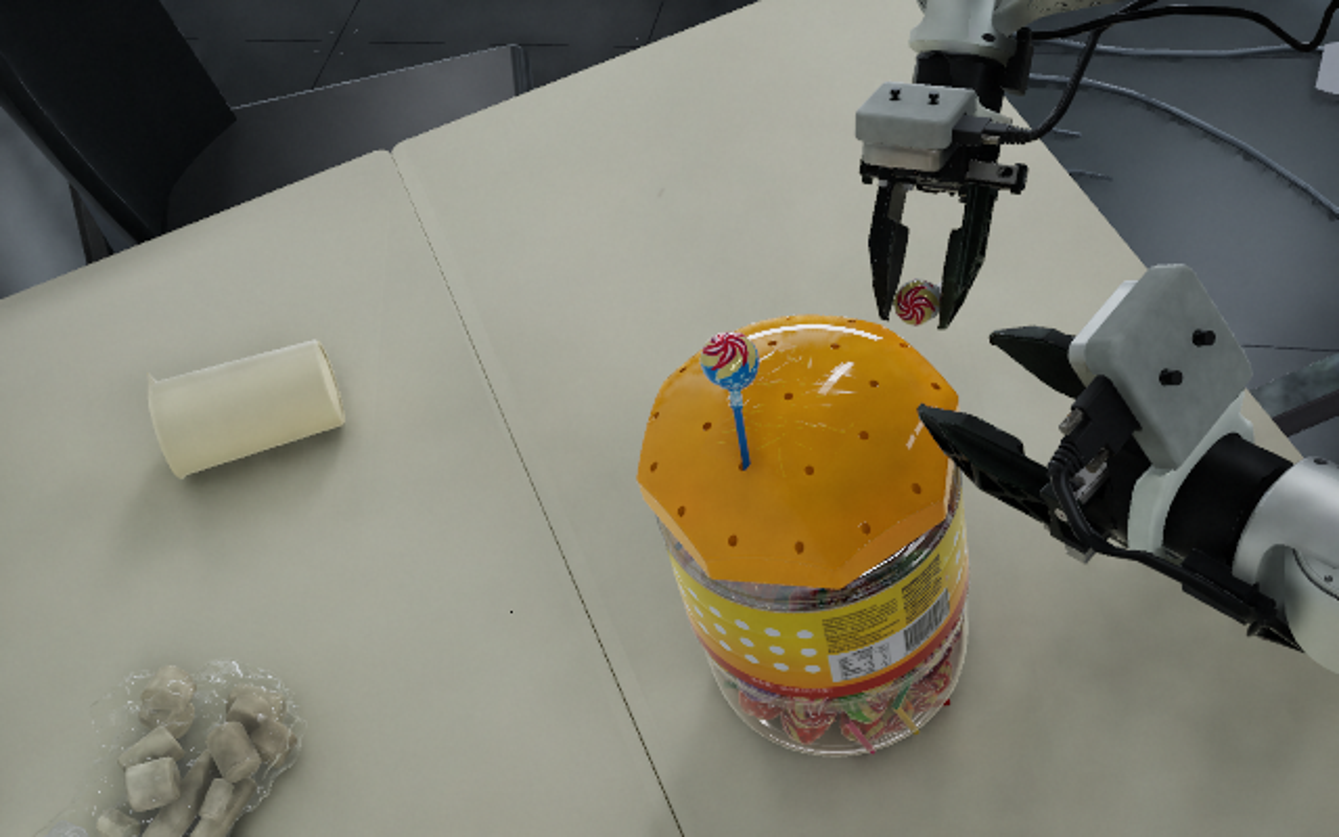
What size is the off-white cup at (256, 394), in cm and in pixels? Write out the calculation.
Real size ≈ 11.7 cm
Endpoints: (154, 429), (332, 370)
Apparent size = √((332 − 154)² + (429 − 370)²) = 188 px
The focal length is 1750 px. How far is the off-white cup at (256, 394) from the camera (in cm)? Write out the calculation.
Distance = focal length × real size / apparent size = 1750 × 11.7 / 188 = 108.9 cm
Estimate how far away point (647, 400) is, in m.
1.095
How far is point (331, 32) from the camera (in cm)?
274.0
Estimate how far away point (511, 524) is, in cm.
105.4
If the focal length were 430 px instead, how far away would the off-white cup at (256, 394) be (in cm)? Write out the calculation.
Distance = focal length × real size / apparent size = 430 × 11.7 / 188 = 26.8 cm
